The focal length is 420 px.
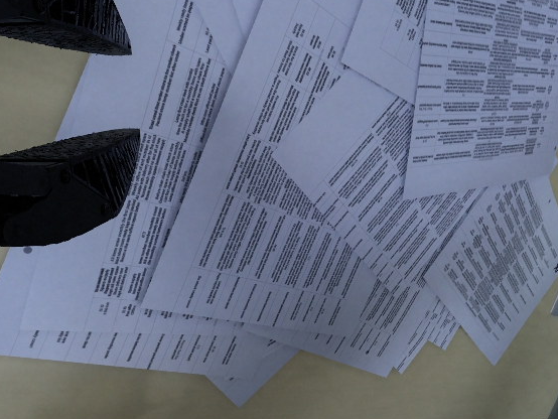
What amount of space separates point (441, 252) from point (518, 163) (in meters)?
0.13

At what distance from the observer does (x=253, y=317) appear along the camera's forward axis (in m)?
0.34

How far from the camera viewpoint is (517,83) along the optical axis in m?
0.41

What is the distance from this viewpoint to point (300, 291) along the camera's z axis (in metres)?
0.36

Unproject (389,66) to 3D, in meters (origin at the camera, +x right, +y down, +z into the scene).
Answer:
(0.086, -0.111, 0.328)

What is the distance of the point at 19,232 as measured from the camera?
110mm

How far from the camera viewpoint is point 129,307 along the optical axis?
0.29 m

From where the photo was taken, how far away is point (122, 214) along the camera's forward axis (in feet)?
0.90

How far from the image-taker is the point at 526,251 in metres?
0.54

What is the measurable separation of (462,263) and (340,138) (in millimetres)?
235

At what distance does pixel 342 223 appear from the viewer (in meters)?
0.35

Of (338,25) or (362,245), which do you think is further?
(362,245)

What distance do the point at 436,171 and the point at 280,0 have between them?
211mm

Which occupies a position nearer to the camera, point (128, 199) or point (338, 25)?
point (128, 199)

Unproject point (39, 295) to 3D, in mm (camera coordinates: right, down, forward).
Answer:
(-147, 53, 263)

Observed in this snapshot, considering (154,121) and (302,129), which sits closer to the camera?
(154,121)

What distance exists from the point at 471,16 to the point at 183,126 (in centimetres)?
26.4
